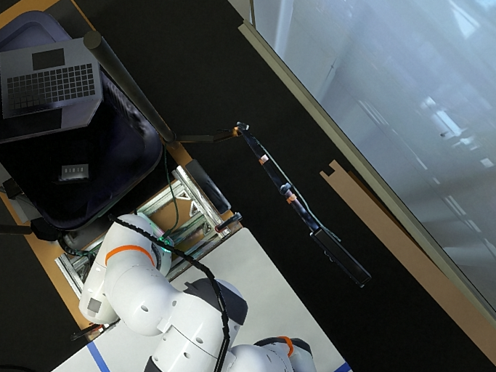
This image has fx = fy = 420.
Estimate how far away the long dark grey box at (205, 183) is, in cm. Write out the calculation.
Actual size ≈ 20.1 cm
Opposite edges: (189, 162), (226, 211)
Size in pixels = √((226 - 189)² + (211 - 162)²) = 61 px
Distance from the camera = focal length · actual size / size in pixels = 420 · 20.1 / 61 = 138.4 cm
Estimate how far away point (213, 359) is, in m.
0.676
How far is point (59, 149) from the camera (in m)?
1.190
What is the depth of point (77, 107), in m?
1.202
